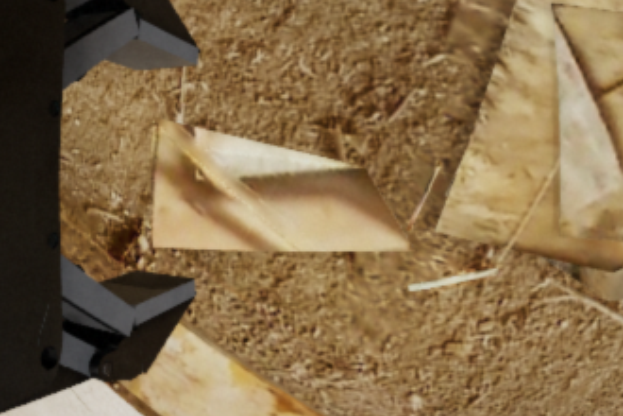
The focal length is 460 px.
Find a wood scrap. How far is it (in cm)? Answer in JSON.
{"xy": [323, 193], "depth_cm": 20.8}
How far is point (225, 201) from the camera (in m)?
0.215
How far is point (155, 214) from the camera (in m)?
0.221
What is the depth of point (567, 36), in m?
0.188
